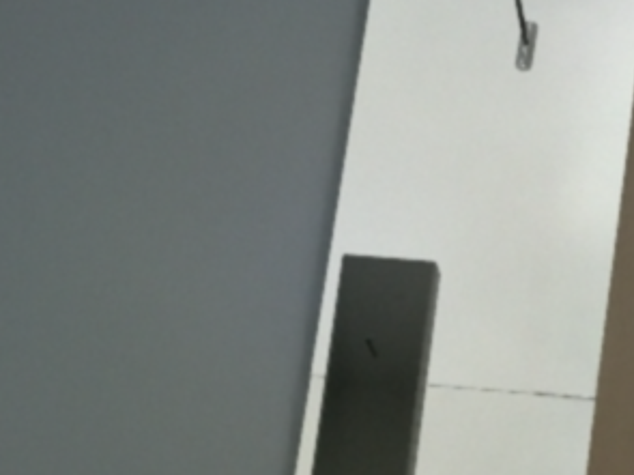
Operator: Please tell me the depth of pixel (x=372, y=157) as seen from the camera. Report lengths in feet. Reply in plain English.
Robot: 15.3 ft or so.
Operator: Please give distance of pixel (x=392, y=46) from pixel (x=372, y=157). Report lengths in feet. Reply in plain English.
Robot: Looks like 0.9 ft.
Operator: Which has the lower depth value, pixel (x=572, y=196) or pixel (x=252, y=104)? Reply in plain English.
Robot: That would be pixel (x=572, y=196).
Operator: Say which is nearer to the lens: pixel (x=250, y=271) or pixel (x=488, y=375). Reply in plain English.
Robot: Pixel (x=488, y=375) is the nearer one.
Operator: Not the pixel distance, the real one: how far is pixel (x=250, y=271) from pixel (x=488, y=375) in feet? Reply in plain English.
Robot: Close to 3.7 ft.
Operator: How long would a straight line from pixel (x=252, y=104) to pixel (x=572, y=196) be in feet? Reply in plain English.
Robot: 4.1 ft or so.
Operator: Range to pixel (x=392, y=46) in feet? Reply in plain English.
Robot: 15.6 ft, roughly.
